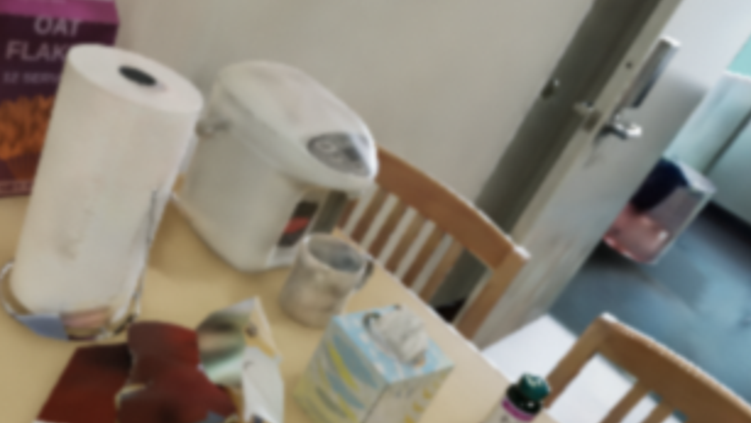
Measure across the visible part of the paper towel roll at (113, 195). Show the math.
Real span ≈ 30.8 cm
Opposite edges: (80, 327), (149, 58)
Span in the image = √((149 − 80)² + (327 − 58)²) = 278 px
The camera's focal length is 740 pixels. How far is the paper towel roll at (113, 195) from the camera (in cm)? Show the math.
Depth = focal length × real span ÷ span in the image = 740 × 30.8 ÷ 278 = 82.0 cm
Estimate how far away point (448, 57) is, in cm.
162.5
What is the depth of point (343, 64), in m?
1.40
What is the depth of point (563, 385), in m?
1.24
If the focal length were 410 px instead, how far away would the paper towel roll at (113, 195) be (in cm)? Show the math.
Depth = focal length × real span ÷ span in the image = 410 × 30.8 ÷ 278 = 45.4 cm
